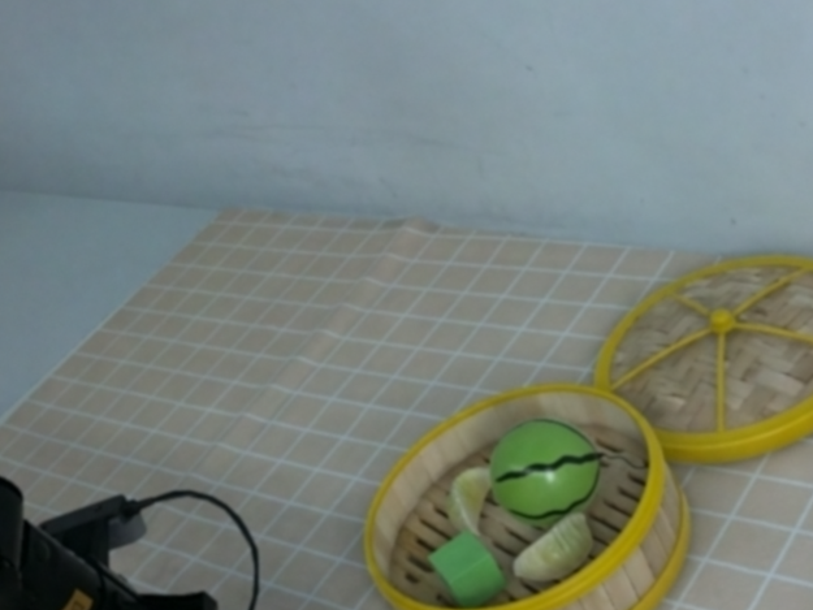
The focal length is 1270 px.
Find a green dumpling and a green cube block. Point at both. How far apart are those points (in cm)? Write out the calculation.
Green dumpling: at (567, 533), depth ≈ 84.1 cm
Green cube block: at (470, 572), depth ≈ 84.1 cm
Difference in the image plane ≈ 7.0 cm
Depth difference = 84.1 - 84.1 = 0.0 cm
Straight-line distance = √(difference in the image plane² + depth difference²) = √(7.0² + 0.0²) = 7.0 cm
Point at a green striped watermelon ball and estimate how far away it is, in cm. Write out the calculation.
Pixel: (566, 471)
Edges: (529, 418), (587, 505)
Size in pixels = √((587 - 529)² + (505 - 418)²) = 105 px
Physical size ≈ 7.0 cm
Distance from the camera = focal length · physical size / size in pixels = 1270 · 7.0 / 105 = 84.7 cm
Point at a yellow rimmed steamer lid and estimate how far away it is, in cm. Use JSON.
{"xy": [706, 396], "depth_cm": 92.2}
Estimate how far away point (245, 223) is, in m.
1.495
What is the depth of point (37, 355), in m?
1.463
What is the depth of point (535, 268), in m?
1.180
